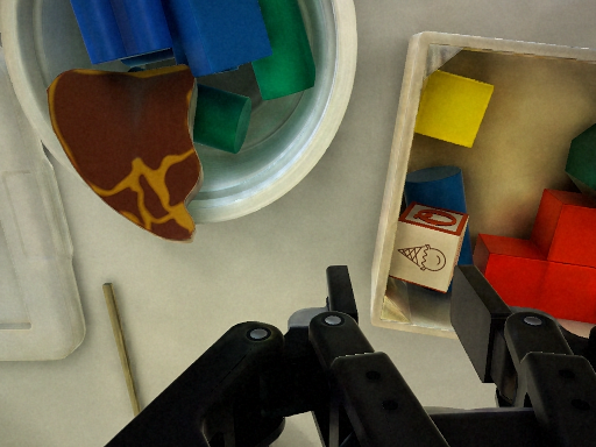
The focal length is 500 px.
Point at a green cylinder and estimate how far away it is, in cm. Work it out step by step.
Pixel: (228, 132)
Endpoints: (211, 147), (226, 90)
Apparent span = sqrt((226 - 211)^2 + (147 - 90)^2) = 59 px
Real span: about 2.9 cm
Depth = focal length * real span / apparent span = 500 * 2.9 / 59 = 24.6 cm
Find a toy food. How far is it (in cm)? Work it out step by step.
Pixel: (123, 164)
Endpoints: (122, 72), (128, 219)
Apparent span = sqrt((128 - 122)^2 + (219 - 72)^2) = 147 px
Real span: about 6.8 cm
Depth = focal length * real span / apparent span = 500 * 6.8 / 147 = 23.1 cm
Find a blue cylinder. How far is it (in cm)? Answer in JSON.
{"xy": [437, 183], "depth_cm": 24.0}
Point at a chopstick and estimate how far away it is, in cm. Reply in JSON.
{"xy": [134, 399], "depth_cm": 34.7}
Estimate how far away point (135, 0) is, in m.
0.21
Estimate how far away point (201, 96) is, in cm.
24.3
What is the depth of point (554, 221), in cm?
24.3
